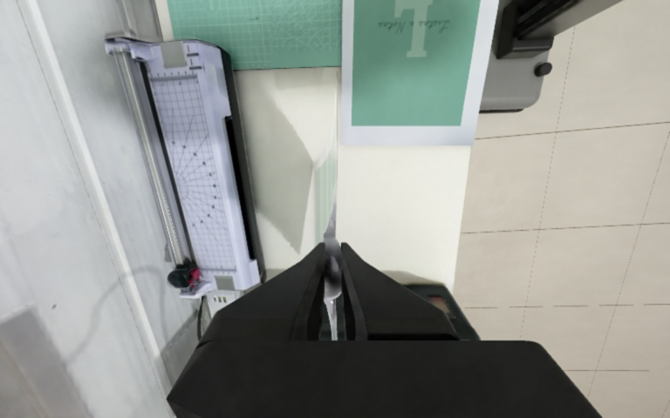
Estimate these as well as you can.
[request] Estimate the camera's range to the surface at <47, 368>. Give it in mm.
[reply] 258mm.
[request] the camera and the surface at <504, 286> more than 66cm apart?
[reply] Yes.
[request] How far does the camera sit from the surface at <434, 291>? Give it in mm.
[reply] 419mm.
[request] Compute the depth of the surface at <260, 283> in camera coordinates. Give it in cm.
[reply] 47.0cm.
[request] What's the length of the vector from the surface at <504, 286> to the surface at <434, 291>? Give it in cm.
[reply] 118.3cm.
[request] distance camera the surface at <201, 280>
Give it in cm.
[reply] 39.7cm.
